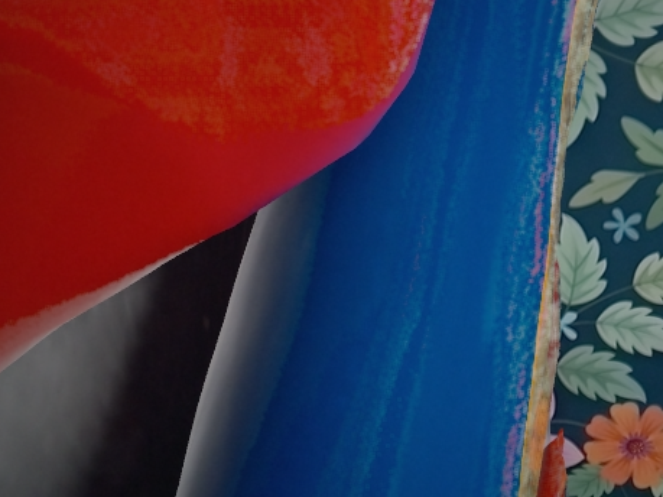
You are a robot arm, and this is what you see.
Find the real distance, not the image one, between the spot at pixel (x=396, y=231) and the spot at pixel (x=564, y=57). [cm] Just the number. 3.9
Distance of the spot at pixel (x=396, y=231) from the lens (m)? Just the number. 0.078
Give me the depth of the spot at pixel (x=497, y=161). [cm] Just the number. 8.5
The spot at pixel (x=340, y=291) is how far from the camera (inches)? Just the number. 3.0
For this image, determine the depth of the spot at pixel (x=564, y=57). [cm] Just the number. 10.2
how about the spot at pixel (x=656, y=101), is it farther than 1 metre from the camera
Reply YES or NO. NO
